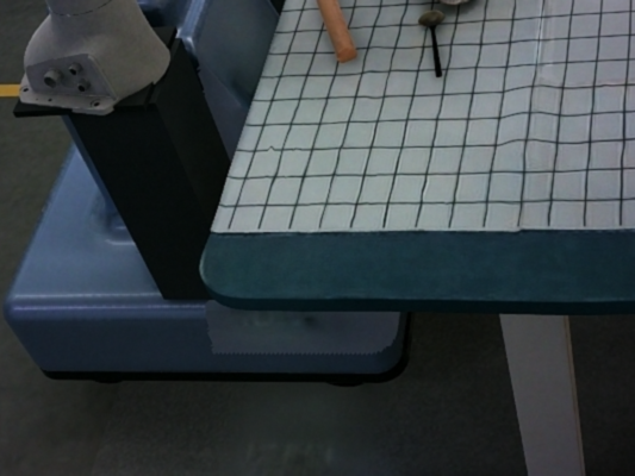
Question: Using depth, how far is the spoon seen at column 433, row 18 from pixel column 150, row 330 in meters? Just the number.
Answer: 0.8

Question: Distance between pixel column 567, row 446 and the brown wooden stick seen at column 349, row 54 please
Measure in meters. Just the number.
Answer: 0.6

Question: please estimate depth for the brown wooden stick seen at column 349, row 54
Measure in meters. Just the number.
Answer: 1.5

Question: Depth-wise, which is further back, the spoon seen at column 433, row 18 or pixel column 511, row 301?
Answer: spoon seen at column 433, row 18

Question: Checking: how far is pixel column 567, row 446 from my camera right now in meters? Just the number.
Answer: 1.6

